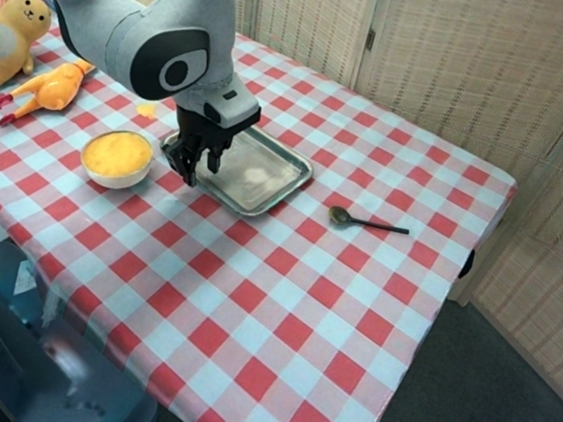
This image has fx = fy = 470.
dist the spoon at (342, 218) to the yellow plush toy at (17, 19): 73.8cm
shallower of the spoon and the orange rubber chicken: The spoon
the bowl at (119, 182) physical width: 11.7cm
